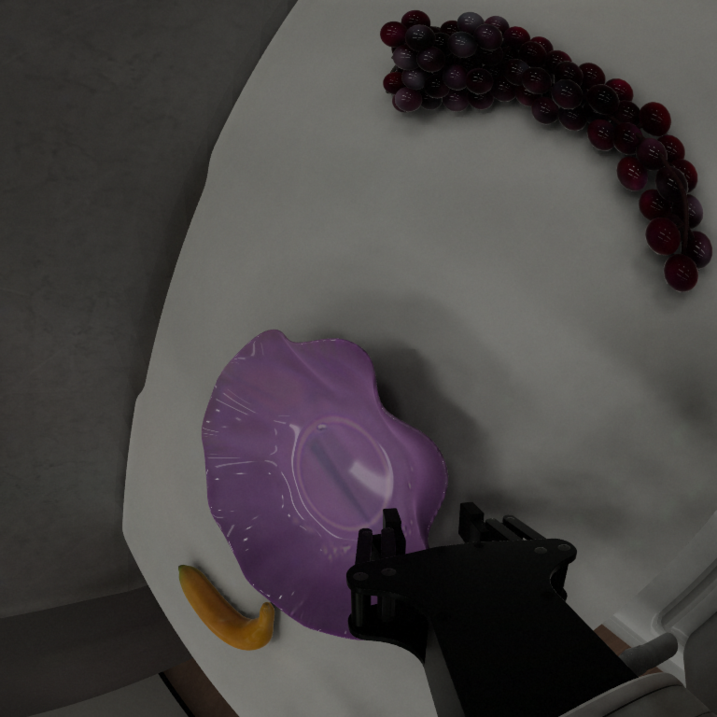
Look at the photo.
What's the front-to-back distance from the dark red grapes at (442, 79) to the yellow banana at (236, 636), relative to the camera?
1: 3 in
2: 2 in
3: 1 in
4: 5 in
4

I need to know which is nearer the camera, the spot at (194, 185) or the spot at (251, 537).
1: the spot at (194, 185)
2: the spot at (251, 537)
2

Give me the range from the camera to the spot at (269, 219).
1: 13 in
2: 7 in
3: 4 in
1

